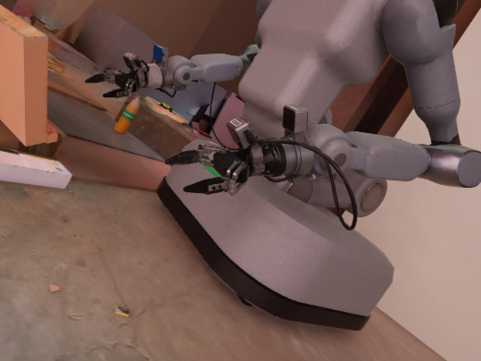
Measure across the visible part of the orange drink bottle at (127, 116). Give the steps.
Physical size ≈ 19.3 cm
Opposite edges: (118, 132), (139, 96)
Size in pixels = √((139 - 118)² + (132 - 96)²) = 42 px
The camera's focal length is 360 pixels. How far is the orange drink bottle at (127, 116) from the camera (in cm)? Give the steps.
Depth = focal length × physical size / size in pixels = 360 × 19.3 / 42 = 165.4 cm
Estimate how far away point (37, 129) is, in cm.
66.4
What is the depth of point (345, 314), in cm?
89.8
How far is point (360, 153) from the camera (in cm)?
66.1
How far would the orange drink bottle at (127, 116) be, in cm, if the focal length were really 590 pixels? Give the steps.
Depth = focal length × physical size / size in pixels = 590 × 19.3 / 42 = 271.1 cm
